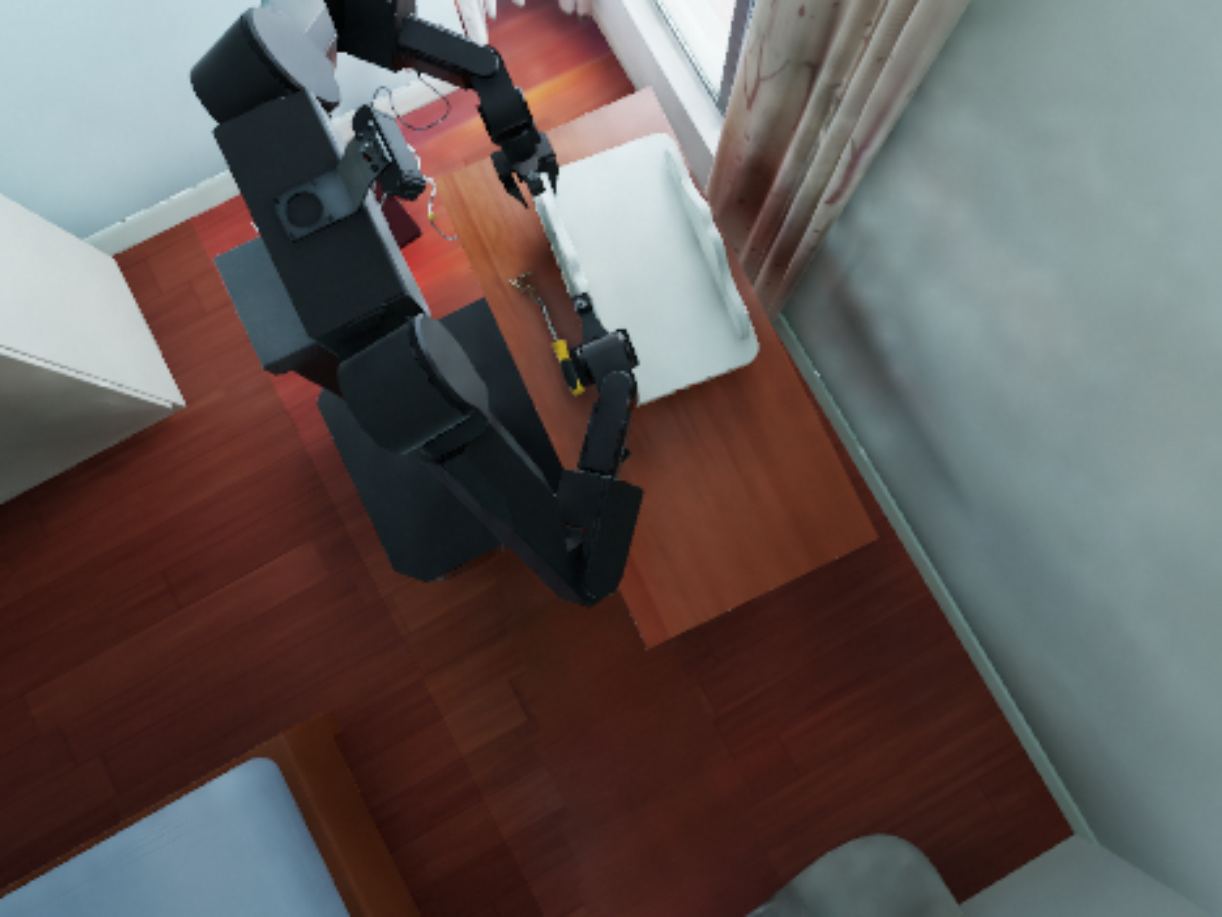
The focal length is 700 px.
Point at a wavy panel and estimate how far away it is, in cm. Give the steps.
Location: (729, 296)
Edge pixels: (671, 146), (749, 333)
Span in pixels = sqrt((749 - 671)**2 + (333 - 146)**2) = 203 px
Physical span ~ 37.8 cm
Depth = focal length * physical span / span in pixels = 700 * 37.8 / 203 = 130.3 cm
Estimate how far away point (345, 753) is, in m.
1.947
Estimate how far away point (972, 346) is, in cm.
124.5
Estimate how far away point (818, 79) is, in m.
1.200
